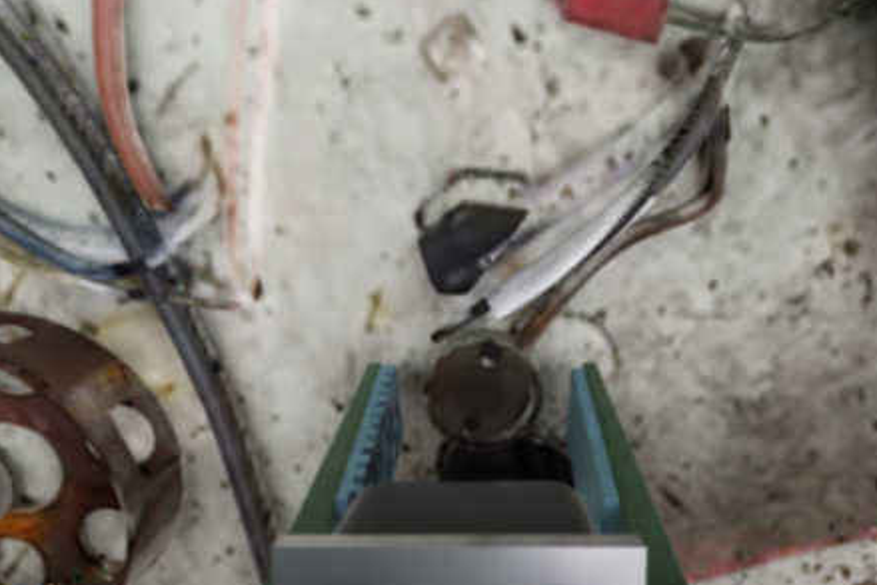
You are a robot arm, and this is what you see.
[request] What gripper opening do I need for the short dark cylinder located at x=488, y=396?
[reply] Around 3 centimetres
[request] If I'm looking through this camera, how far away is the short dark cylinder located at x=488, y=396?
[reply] Around 15 centimetres
